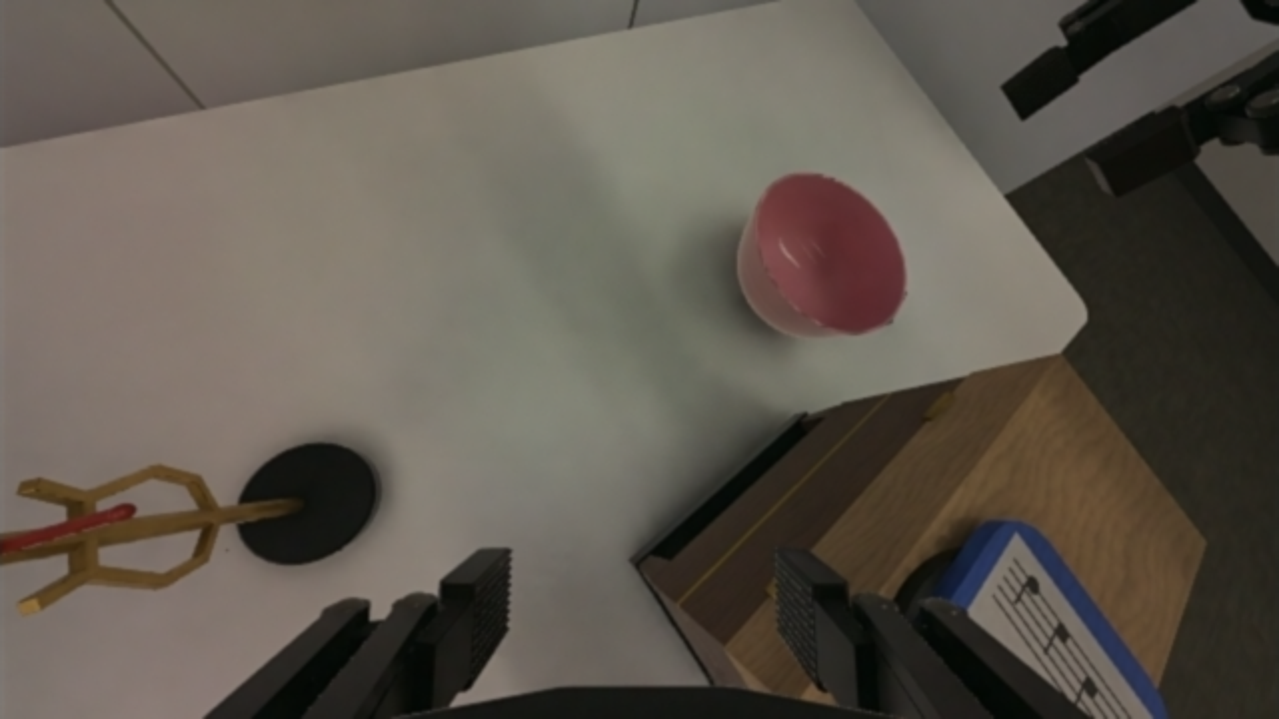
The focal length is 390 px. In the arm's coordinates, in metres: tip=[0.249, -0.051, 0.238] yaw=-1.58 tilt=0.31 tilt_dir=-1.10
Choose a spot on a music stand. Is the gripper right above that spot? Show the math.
Music stand: at (310, 480)
Going straight down, the gripper lands at: (560, 508)
Error right in the image ≈ -0.151 m
Error up in the image ≈ 0.022 m
Image right, in the arm's axes = (cos(yaw), sin(yaw)) = (cos(-1.58), sin(-1.58)) = (-0.009, -1.000)
Image up, in the arm's axes = (-sin(yaw), cos(yaw)) = (1.000, -0.009)
Move = error right × image right + error up × image up = -0.151 × (-0.009, -1.000) + 0.022 × (1.000, -0.009) = (0.023, 0.151) m
Goal = tip + move = (0.249, -0.051) + (0.023, 0.151) = (0.272, 0.100) m
Length of the move = √(0.023² + 0.151²) = 0.153 m
Lined up (within 0.02 m)? 0.153 ≥ 0.02, so no
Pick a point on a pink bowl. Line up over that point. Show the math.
Pink bowl: at (808, 286)
Going straight down, the gripper lands at: (560, 508)
Error right in the image ≈ 0.234 m
Error up in the image ≈ 0.205 m
Image right, in the arm's axes = (cos(yaw), sin(yaw)) = (cos(-1.58), sin(-1.58)) = (-0.009, -1.000)
Image up, in the arm's axes = (-sin(yaw), cos(yaw)) = (1.000, -0.009)
Move = error right × image right + error up × image up = 0.234 × (-0.009, -1.000) + 0.205 × (1.000, -0.009) = (0.203, -0.236) m
Goal = tip + move = (0.249, -0.051) + (0.203, -0.236) = (0.452, -0.287) m
Length of the move = √(0.203² + (-0.236)²) = 0.311 m
Lined up before the move (within 0.02 m)? 0.311 ≥ 0.02, so no
